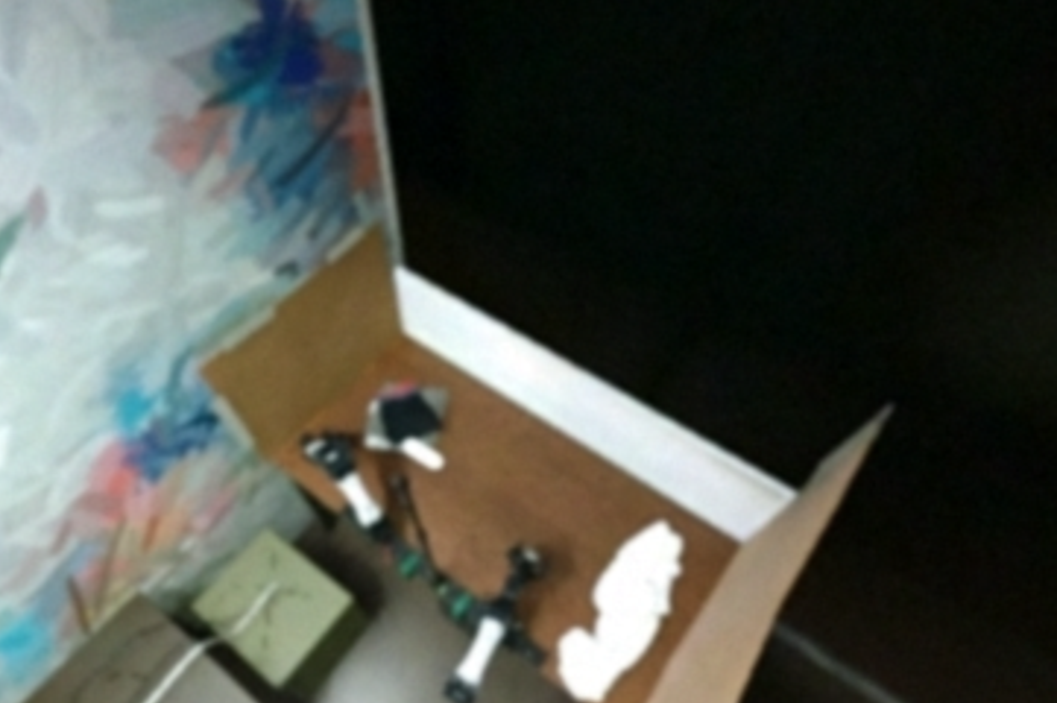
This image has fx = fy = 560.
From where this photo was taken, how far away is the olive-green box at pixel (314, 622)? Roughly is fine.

Roughly 2.1 m from the viewpoint.

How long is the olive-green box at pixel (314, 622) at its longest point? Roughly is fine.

around 0.6 m

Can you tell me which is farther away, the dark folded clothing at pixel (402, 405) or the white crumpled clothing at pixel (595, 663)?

The dark folded clothing is the farther one.

